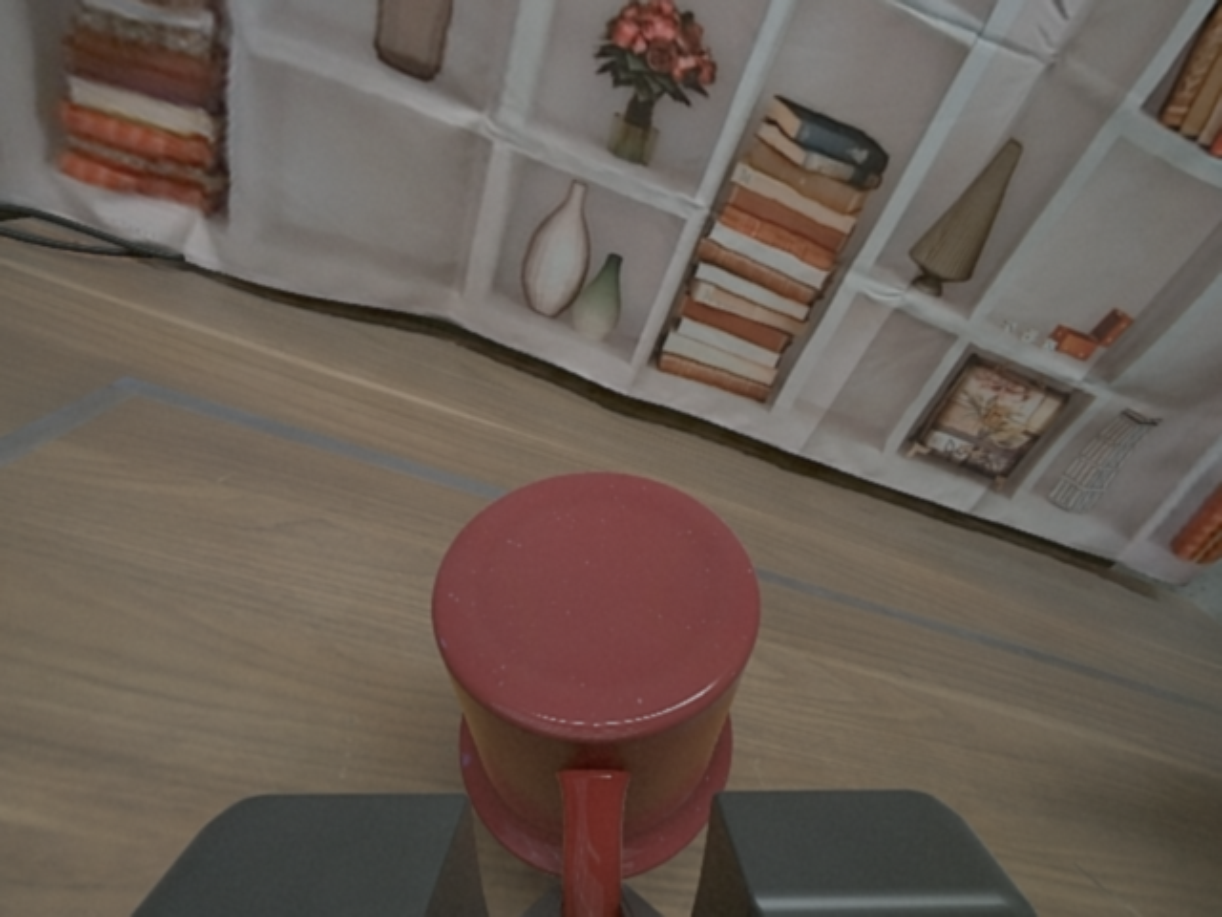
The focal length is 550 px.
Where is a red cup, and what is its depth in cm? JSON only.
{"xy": [598, 759], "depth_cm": 11.6}
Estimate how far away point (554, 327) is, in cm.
57.1
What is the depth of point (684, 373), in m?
0.58
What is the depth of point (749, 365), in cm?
58.8
